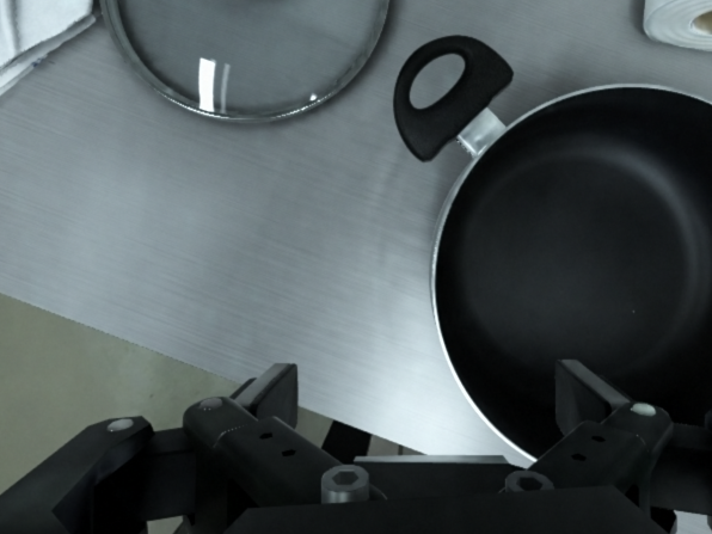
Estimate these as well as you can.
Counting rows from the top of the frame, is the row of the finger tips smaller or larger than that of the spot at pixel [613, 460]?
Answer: smaller
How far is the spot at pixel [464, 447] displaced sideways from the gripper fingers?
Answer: right by 3.5 cm
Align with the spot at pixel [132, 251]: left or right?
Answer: left
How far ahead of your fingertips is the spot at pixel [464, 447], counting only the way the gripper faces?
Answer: 21.1 cm
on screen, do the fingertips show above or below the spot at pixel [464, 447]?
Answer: above
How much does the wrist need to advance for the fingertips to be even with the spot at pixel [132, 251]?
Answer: 21.5 cm
